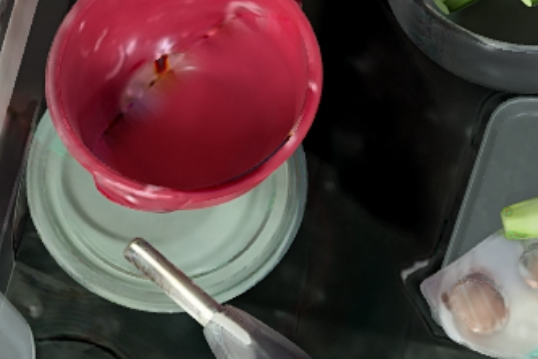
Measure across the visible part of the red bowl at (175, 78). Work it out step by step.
Physical span ~ 17.3 cm
Edge pixels: (53, 125), (316, 37)
Span in the image = sqrt((316 - 53)**2 + (125 - 37)**2) = 277 px
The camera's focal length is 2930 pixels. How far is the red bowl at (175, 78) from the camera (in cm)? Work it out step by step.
Distance from the camera = focal length * physical span / span in the image = 2930 * 17.3 / 277 = 183.0 cm
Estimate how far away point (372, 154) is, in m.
1.996
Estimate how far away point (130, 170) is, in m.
1.916
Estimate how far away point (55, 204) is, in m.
1.914
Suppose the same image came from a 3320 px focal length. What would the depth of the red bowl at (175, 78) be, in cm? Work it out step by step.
Distance from the camera = focal length * physical span / span in the image = 3320 * 17.3 / 277 = 207.4 cm
